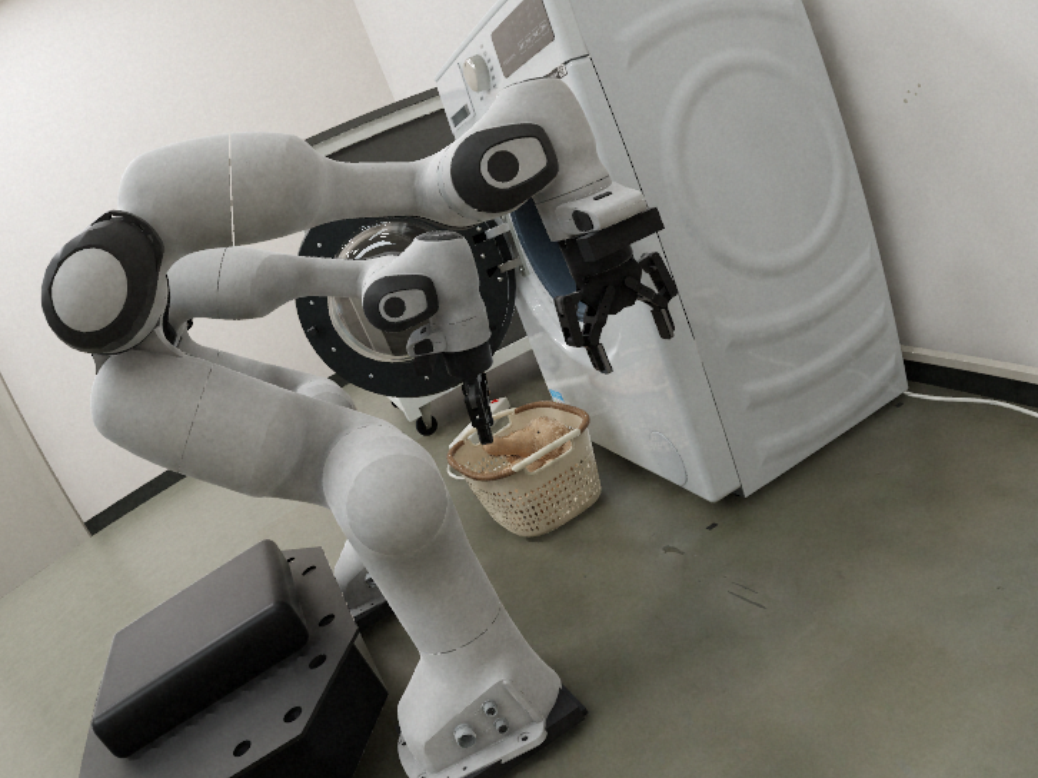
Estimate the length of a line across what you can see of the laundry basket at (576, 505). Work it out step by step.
Actual size ≈ 23.6 cm
Opposite edges: (479, 498), (588, 433)
Size in pixels = √((588 - 479)² + (498 - 433)²) = 127 px
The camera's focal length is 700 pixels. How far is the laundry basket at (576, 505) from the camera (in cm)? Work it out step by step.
Depth = focal length × actual size / size in pixels = 700 × 23.6 / 127 = 130.1 cm
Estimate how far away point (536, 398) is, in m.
1.959
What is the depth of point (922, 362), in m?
1.172
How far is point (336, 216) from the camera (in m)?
0.668
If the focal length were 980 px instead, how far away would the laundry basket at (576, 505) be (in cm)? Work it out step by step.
Depth = focal length × actual size / size in pixels = 980 × 23.6 / 127 = 182.1 cm
